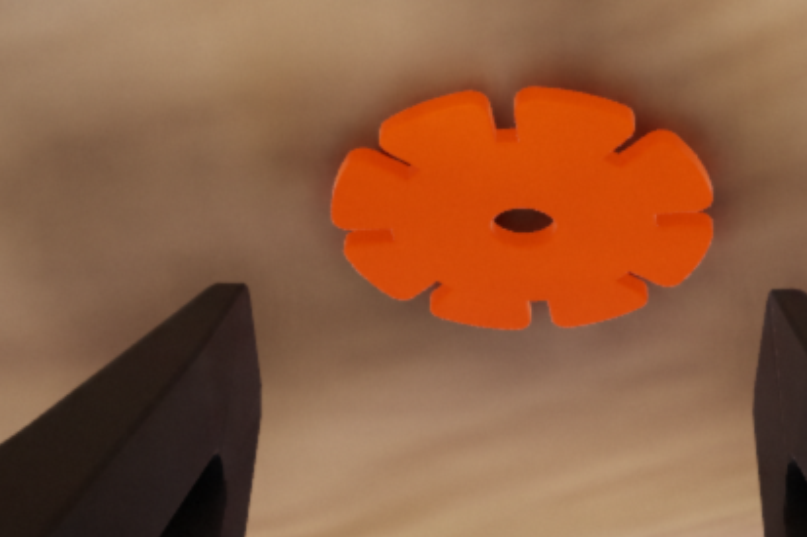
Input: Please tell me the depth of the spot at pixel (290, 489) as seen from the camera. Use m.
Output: 0.163 meters or so.
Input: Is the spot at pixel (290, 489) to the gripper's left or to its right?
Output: I'd say left.
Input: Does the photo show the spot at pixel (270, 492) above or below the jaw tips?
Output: The spot at pixel (270, 492) appears below the jaw tips in the photo.
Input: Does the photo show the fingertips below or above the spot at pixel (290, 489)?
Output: The fingertips appear above the spot at pixel (290, 489) in the photo.
